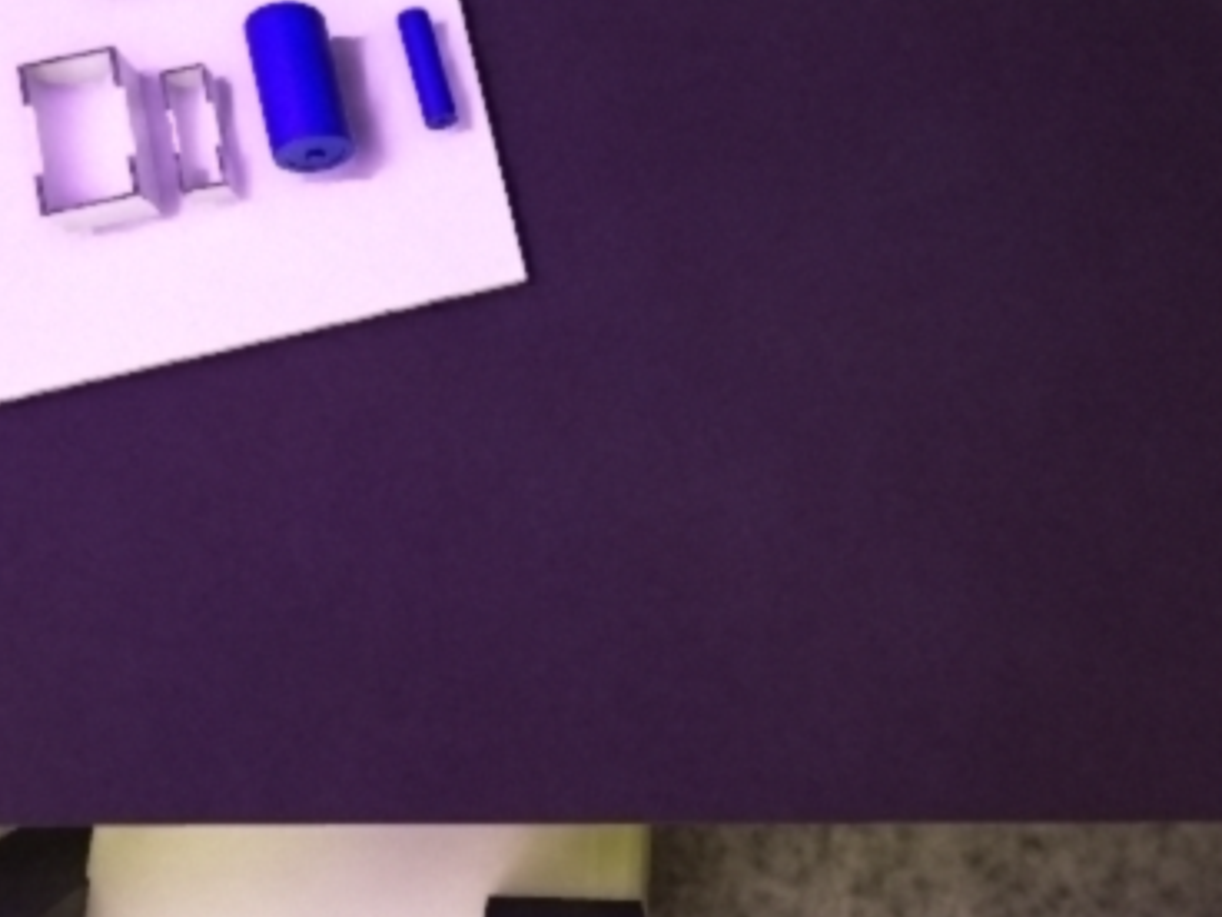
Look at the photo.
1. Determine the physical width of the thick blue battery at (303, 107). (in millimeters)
32 millimeters
